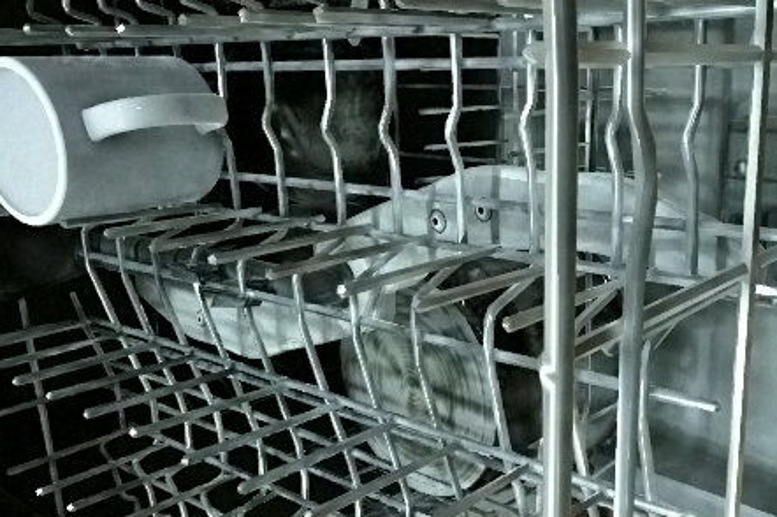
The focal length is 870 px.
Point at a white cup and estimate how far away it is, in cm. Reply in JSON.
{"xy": [106, 131], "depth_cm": 40.8}
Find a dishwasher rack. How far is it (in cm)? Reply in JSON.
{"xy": [306, 292], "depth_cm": 45.2}
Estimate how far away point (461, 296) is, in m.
0.30
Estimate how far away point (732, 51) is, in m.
0.21
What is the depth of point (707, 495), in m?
0.78
